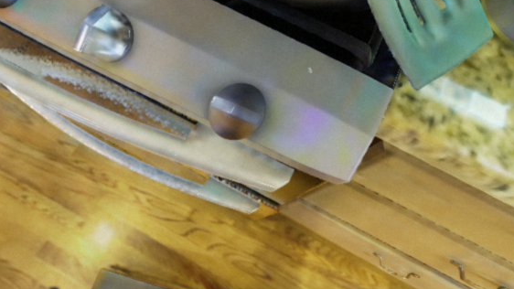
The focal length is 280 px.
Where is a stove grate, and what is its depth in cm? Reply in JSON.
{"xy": [320, 29], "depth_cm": 24.4}
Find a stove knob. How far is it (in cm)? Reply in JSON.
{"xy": [102, 26], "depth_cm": 22.9}
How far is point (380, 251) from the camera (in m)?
0.720
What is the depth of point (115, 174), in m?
1.084
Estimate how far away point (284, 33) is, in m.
0.296
